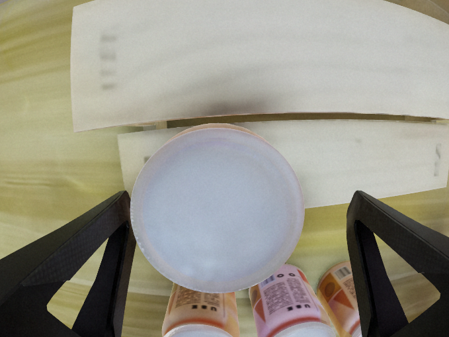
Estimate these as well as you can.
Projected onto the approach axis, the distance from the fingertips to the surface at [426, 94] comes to 4.4 cm.
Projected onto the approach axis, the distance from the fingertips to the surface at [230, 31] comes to 4.9 cm.
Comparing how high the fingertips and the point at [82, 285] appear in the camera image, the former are higher.
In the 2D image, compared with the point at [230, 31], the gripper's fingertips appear lower.
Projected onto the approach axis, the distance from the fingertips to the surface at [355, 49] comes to 5.0 cm.
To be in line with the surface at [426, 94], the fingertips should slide 11.1 cm right.
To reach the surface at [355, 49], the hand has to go right.
